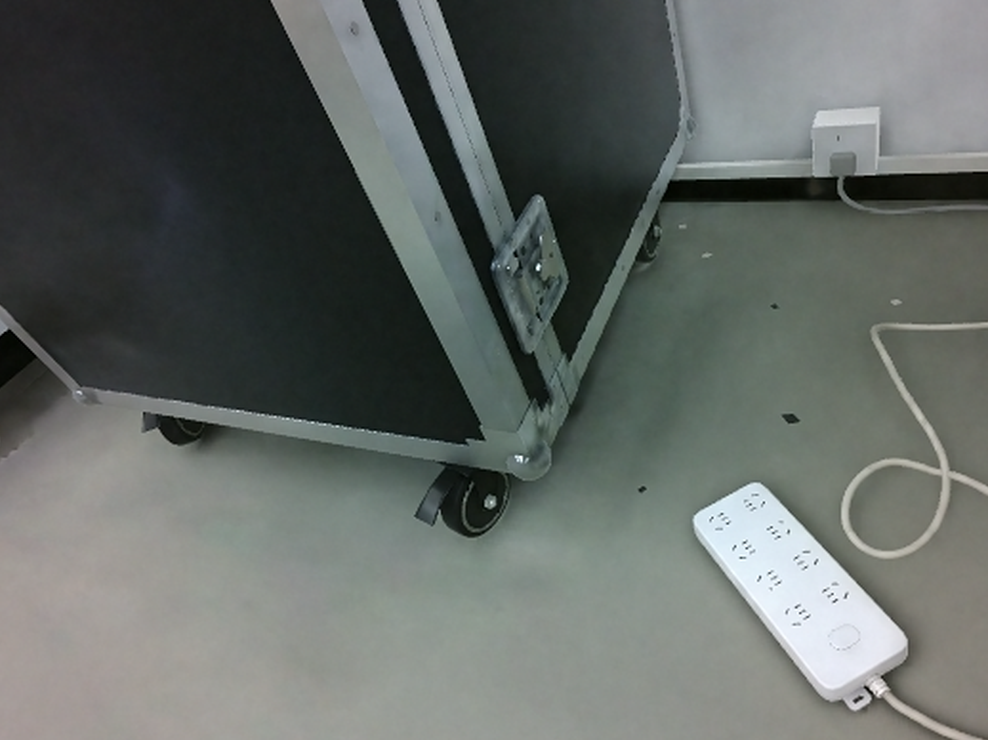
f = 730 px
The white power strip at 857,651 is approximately 95mm in width.
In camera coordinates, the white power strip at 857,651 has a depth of 654mm.
